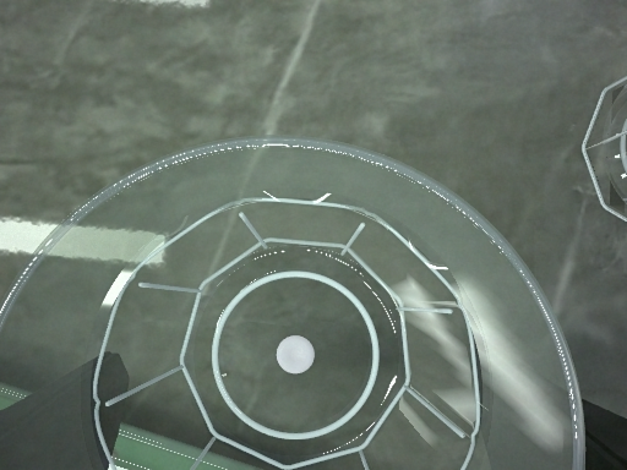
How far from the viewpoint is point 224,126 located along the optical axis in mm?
223

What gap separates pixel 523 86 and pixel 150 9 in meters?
0.135

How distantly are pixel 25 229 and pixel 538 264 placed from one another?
0.181 metres

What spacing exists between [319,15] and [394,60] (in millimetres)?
31

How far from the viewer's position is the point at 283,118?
223 millimetres

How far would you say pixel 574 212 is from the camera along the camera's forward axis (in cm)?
22.2

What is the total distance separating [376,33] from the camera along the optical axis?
0.223 m

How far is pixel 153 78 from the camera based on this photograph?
0.733 feet

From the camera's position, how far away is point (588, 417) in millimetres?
94

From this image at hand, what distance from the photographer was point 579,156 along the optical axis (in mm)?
222

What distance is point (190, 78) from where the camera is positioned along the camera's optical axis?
0.733ft

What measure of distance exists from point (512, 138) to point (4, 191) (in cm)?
18.0

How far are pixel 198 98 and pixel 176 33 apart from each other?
0.96 inches

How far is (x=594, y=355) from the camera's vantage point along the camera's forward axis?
221 mm

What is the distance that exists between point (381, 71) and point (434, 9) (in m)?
0.029

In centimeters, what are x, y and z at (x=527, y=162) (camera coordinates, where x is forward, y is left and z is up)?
(22.2, -7.5, 2.6)

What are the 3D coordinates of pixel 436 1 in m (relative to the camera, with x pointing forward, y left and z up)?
(0.223, -0.043, 0.082)

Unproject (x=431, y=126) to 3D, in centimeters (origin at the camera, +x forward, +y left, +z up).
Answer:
(22.3, -4.2, 3.8)
